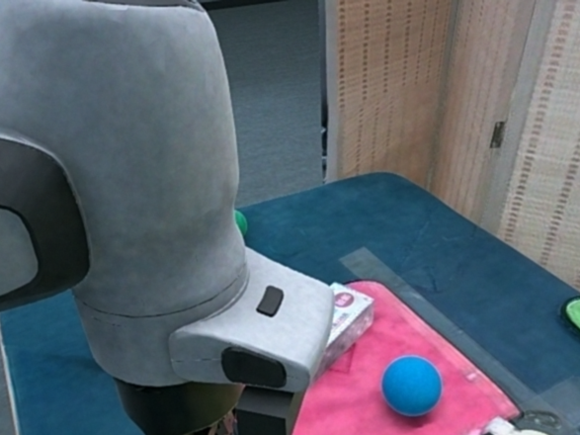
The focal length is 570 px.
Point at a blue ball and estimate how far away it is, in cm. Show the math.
Location: (412, 377)
Opposite edges: (381, 386), (442, 386)
Size in pixels = 442 - 381 = 61 px
Actual size: about 6.1 cm
Distance = focal length * actual size / size in pixels = 570 * 6.1 / 61 = 57.0 cm
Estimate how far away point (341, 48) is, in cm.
96.5
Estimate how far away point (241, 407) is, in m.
0.269
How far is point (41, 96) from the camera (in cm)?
19.2
